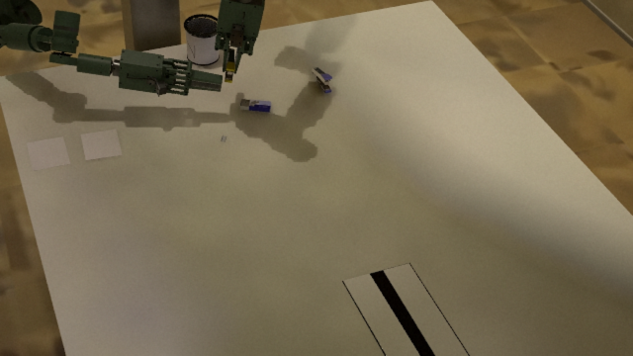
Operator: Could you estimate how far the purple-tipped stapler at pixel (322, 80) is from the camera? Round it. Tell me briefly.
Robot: Looks like 2.2 m.
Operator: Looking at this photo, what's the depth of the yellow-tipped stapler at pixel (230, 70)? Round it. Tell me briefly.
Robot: It's about 2.0 m away.
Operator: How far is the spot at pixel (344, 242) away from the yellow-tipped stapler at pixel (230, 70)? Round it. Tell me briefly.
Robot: Just about 0.5 m.
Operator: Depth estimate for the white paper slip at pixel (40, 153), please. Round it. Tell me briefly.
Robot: It's about 2.0 m away.
